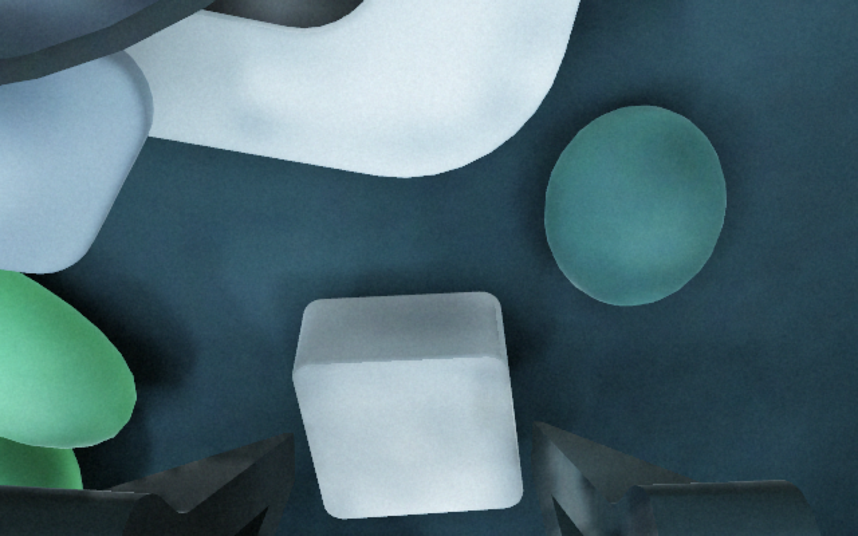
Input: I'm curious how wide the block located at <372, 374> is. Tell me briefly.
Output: Looks like 39 millimeters.
